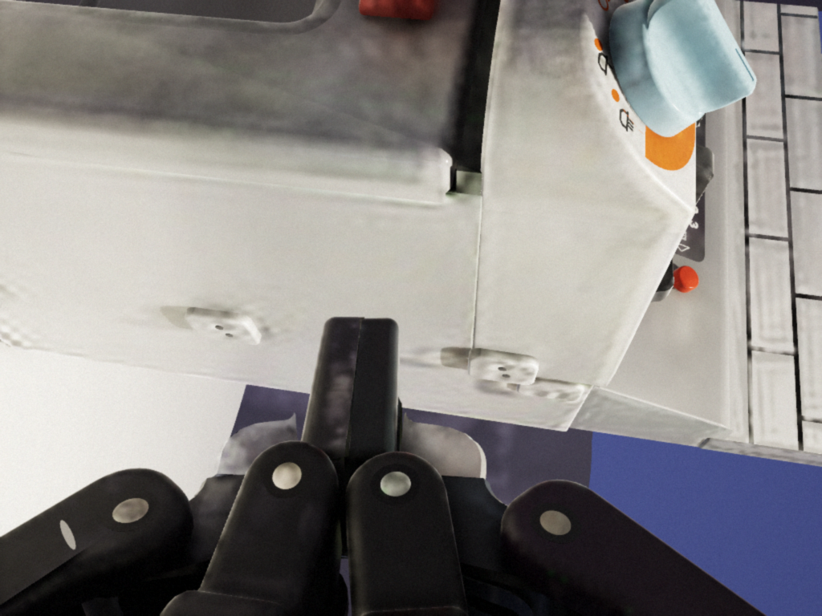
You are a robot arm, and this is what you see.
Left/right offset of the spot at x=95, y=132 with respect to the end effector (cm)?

left 9.4 centimeters

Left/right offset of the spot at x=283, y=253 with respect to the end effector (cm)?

left 4.2 centimeters

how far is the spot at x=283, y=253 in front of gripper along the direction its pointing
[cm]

15.0 centimeters

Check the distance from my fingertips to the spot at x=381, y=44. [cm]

14.8 centimeters

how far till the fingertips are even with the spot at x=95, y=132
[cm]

12.6 centimeters

